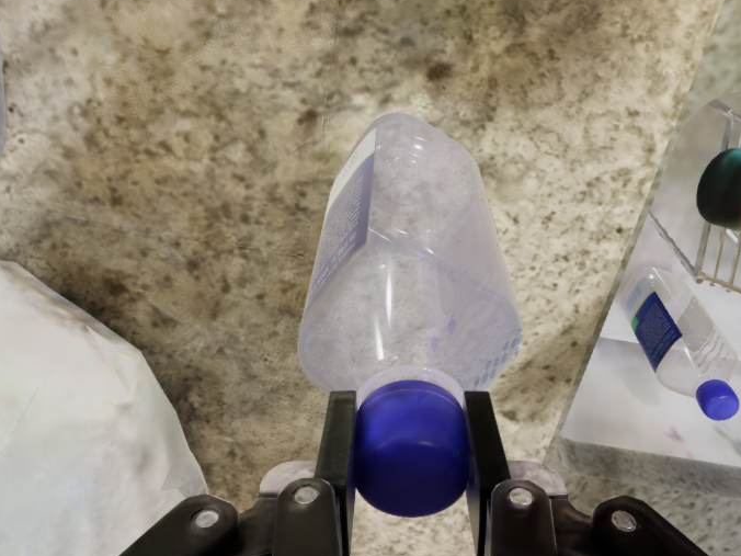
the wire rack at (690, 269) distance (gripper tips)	38.0 centimetres
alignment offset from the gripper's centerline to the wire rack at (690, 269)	right: 22.0 centimetres and down: 7.0 centimetres
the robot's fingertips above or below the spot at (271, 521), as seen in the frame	above
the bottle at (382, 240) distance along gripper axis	2.6 centimetres
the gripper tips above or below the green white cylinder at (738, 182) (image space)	below
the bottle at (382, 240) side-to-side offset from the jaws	left: 0.8 centimetres
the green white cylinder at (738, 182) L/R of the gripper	right
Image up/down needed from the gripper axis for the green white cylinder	up
